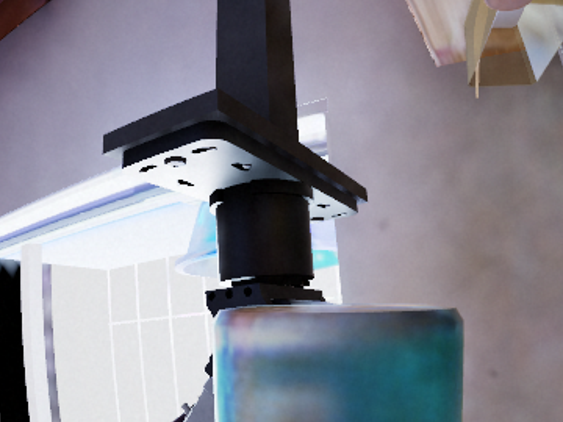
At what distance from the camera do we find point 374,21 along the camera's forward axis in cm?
67.7

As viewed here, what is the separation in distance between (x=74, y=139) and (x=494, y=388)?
2.884 ft

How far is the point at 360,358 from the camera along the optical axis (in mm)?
60

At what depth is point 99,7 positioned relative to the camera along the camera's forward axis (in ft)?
3.359

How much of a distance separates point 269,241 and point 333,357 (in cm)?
23.7

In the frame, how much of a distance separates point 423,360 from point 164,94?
84.8cm

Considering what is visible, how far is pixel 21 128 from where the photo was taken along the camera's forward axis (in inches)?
42.75

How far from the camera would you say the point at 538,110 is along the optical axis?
54.3 cm

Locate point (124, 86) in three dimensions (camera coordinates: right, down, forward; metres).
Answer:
(-0.301, -0.242, 0.910)

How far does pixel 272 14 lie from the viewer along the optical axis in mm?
352

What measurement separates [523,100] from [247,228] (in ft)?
1.415

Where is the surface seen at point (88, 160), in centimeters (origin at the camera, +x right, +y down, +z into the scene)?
(-37.4, -10.6, 92.1)

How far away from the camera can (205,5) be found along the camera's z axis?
2.785ft

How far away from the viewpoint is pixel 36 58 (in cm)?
112.0

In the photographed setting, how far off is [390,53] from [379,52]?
0.016 m

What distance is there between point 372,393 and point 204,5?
2.950 feet

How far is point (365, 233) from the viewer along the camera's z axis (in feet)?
2.039

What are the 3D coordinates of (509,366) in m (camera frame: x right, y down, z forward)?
(0.258, 0.173, 0.504)
